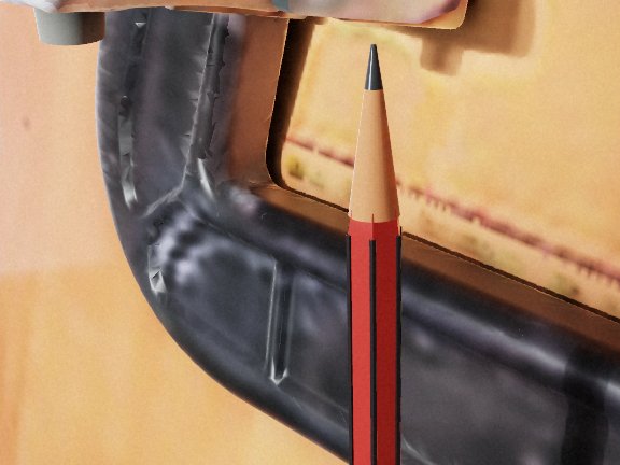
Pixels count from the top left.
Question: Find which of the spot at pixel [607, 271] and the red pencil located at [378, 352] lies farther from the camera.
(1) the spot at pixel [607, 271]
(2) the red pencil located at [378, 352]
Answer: (1)

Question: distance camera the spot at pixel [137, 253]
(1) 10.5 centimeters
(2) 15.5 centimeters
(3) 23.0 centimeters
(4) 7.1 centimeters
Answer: (3)

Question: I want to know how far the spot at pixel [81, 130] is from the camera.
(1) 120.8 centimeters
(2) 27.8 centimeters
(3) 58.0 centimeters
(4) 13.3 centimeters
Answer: (2)

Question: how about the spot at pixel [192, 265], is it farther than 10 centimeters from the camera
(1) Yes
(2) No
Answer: (1)

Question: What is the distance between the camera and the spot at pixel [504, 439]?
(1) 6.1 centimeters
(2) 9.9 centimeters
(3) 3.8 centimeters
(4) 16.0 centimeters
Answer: (4)

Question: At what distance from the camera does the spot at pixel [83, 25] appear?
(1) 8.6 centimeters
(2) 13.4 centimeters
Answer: (2)

